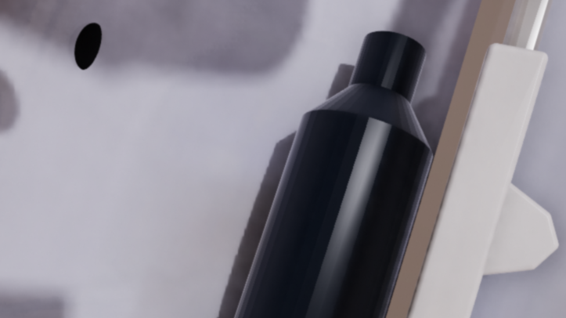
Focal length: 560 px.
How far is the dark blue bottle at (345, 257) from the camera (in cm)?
22.6
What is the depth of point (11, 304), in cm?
22.1
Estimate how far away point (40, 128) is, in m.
0.214
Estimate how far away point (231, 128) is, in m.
0.270
